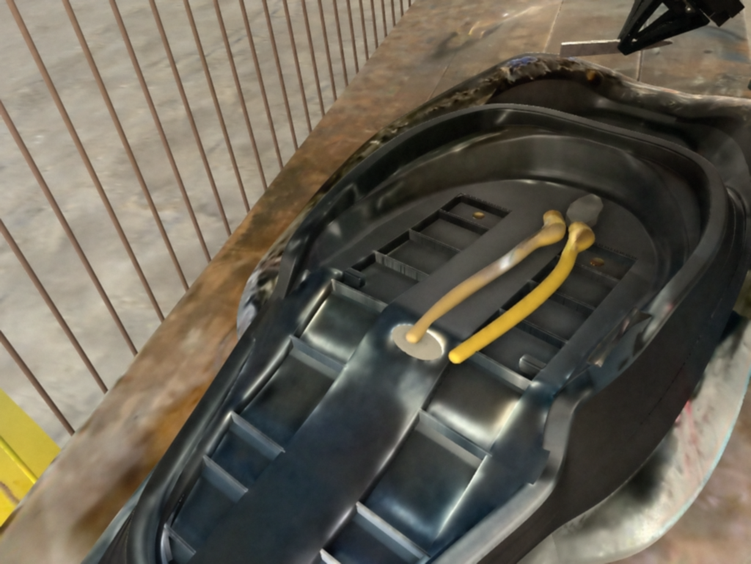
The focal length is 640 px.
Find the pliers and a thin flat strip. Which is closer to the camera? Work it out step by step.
Pliers: at (579, 228), depth ≈ 59.0 cm
Thin flat strip: at (595, 49), depth ≈ 67.2 cm
Depths: 59.0 < 67.2
Answer: pliers
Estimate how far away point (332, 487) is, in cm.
45.3
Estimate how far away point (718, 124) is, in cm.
70.3
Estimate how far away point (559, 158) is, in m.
0.695
